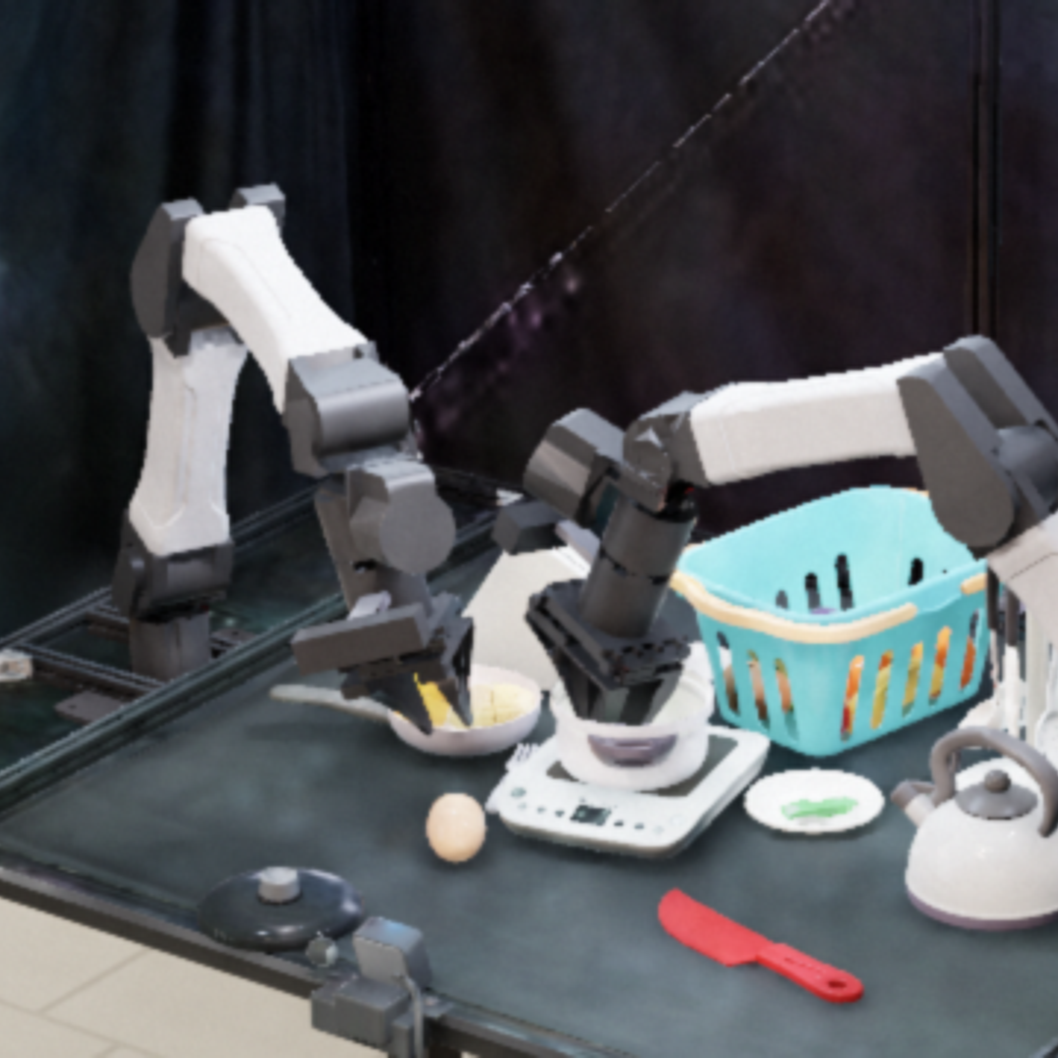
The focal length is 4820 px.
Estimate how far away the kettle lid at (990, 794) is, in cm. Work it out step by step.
Real span ≈ 5.6 cm
Edges: (955, 794), (1037, 794)
Apparent span = 1037 - 955 = 82 px
Distance from the camera = focal length · real span / apparent span = 4820 · 5.6 / 82 = 329.2 cm
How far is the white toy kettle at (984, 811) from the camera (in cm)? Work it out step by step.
Real span ≈ 14.2 cm
Edges: (970, 726), (1005, 930)
Apparent span = √((1005 - 970)² + (930 - 726)²) = 207 px
Distance from the camera = focal length · real span / apparent span = 4820 · 14.2 / 207 = 330.6 cm
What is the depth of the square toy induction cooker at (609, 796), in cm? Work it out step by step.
Real span ≈ 17.9 cm
Edges: (497, 802), (743, 789)
Apparent span = √((743 - 497)² + (802 - 789)²) = 246 px
Distance from the camera = focal length · real span / apparent span = 4820 · 17.9 / 246 = 350.7 cm
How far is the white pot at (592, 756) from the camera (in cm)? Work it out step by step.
Real span ≈ 10.9 cm
Edges: (555, 739), (707, 725)
Apparent span = √((707 - 555)² + (739 - 725)²) = 153 px
Distance from the camera = focal length · real span / apparent span = 4820 · 10.9 / 153 = 343.4 cm
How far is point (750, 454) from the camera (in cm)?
329.7
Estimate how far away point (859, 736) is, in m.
3.570
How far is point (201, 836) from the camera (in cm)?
349.8
